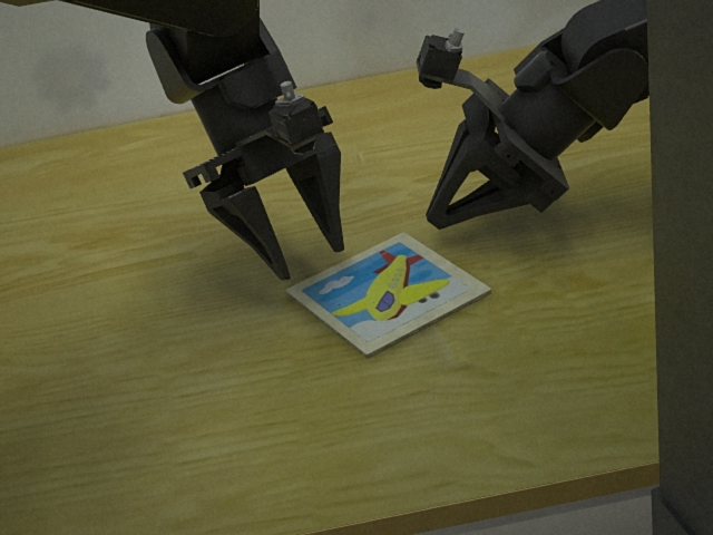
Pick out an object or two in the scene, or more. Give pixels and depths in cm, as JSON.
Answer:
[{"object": "airplane puzzle board", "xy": [323, 315], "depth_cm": 94.1}]

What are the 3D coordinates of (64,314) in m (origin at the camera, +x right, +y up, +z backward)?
(-0.224, -0.036, -1.001)

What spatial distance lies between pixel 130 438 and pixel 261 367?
0.104 m

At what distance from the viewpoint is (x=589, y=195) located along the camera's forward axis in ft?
3.389

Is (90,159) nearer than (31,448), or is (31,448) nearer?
(31,448)

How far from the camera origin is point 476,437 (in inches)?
32.08

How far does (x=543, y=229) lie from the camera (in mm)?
1003

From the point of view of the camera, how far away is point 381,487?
79.0 cm

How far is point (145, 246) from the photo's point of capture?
106.8 centimetres

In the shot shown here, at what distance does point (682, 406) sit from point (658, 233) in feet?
0.225

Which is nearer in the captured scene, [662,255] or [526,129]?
[662,255]

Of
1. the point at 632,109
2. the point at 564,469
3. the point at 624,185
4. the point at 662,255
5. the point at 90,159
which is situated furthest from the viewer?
the point at 90,159

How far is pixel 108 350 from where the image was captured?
95.2 centimetres

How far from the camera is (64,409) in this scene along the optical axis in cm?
90.1

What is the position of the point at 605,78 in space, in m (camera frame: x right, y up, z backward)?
(0.171, 0.130, -0.900)

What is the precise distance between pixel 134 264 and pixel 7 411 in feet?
0.604

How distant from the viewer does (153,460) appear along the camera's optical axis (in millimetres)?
842

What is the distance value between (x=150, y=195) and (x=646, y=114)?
43.5 centimetres
